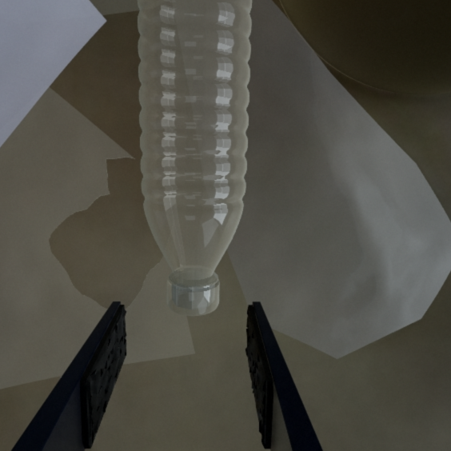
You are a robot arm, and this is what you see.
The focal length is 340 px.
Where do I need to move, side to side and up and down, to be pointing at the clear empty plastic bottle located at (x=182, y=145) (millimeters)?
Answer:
2 millimetres to the left, then 84 millimetres up
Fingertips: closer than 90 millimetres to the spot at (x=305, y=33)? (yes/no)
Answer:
no
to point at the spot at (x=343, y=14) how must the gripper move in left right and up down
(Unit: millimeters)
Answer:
70 millimetres to the right, then 141 millimetres up
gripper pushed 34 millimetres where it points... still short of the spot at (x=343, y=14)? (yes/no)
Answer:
no
